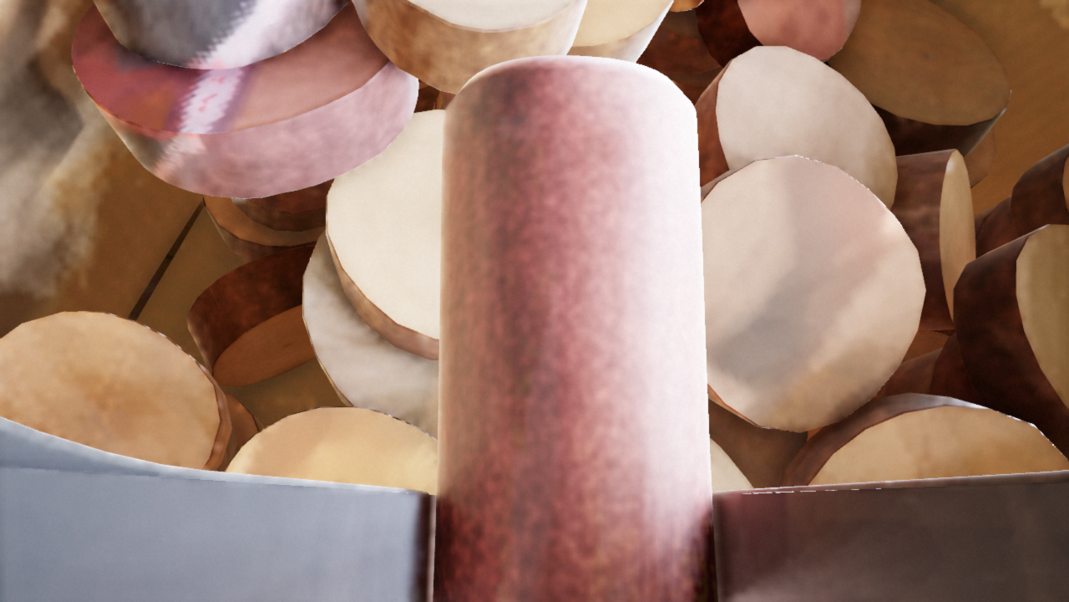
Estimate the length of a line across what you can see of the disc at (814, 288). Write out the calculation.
True span ≈ 6.1 cm
Endpoints: (810, 158), (819, 427)
Span in pixels = √((819 - 810)² + (427 - 158)²) = 269 px
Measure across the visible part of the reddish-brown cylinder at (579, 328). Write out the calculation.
True span ≈ 2.9 cm
Endpoints: (439, 328), (704, 328)
Span in pixels = 704 - 439 = 265 px
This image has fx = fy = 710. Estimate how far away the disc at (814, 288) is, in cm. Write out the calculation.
Depth = focal length · true span / span in pixels = 710 · 6.1 / 269 = 16.1 cm
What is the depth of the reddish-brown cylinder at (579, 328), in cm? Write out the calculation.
Depth = focal length · true span / span in pixels = 710 · 2.9 / 265 = 7.8 cm
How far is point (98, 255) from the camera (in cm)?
21.4
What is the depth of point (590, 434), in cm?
7.0
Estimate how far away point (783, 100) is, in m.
0.19
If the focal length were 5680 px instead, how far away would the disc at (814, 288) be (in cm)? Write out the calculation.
Depth = focal length · true span / span in pixels = 5680 · 6.1 / 269 = 128.8 cm
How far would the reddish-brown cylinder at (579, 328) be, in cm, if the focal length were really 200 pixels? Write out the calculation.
Depth = focal length · true span / span in pixels = 200 · 2.9 / 265 = 2.2 cm
